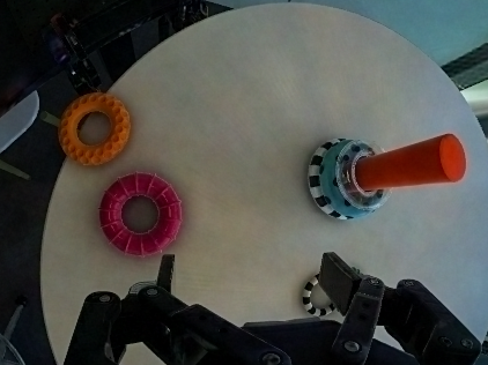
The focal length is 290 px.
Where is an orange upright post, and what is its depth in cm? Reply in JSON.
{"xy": [386, 171], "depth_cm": 24.5}
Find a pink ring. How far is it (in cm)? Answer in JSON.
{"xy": [122, 192], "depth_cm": 30.8}
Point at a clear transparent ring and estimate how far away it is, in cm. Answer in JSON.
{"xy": [377, 201], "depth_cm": 29.3}
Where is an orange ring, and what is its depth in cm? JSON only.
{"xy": [108, 146], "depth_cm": 31.1}
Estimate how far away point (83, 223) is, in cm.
32.7
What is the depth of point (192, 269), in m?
0.341
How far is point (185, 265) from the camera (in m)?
0.340
